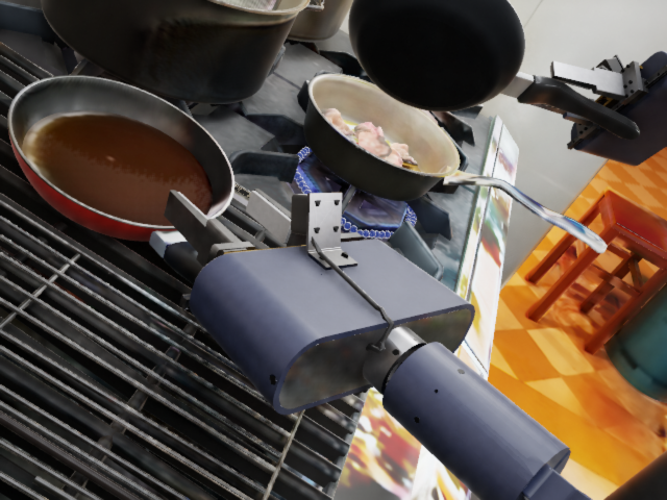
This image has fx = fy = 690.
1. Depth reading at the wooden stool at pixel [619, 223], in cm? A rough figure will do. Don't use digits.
two hundred twenty centimetres
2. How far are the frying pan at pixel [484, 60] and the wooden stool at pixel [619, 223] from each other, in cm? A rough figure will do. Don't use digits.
one hundred seventy-three centimetres
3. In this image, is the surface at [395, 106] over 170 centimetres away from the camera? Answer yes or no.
no
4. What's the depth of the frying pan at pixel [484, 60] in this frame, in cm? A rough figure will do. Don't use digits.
sixty-six centimetres
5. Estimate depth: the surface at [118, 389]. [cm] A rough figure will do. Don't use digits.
forty-six centimetres
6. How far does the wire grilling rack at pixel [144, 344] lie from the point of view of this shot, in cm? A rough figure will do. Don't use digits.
forty-seven centimetres
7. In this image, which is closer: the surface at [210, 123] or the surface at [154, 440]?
the surface at [154, 440]
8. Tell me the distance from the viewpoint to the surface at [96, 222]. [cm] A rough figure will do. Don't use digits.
fifty-one centimetres
